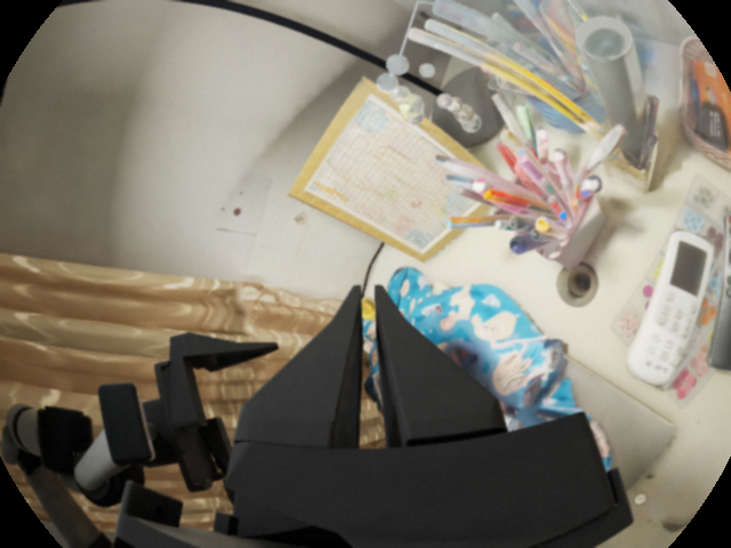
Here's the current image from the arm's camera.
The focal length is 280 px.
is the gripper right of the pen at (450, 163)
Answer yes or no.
no
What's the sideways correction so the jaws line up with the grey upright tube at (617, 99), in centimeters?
16.7 cm to the right
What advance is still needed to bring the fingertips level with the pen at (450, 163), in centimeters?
14.7 cm
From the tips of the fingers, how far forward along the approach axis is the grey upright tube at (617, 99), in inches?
2.6 in
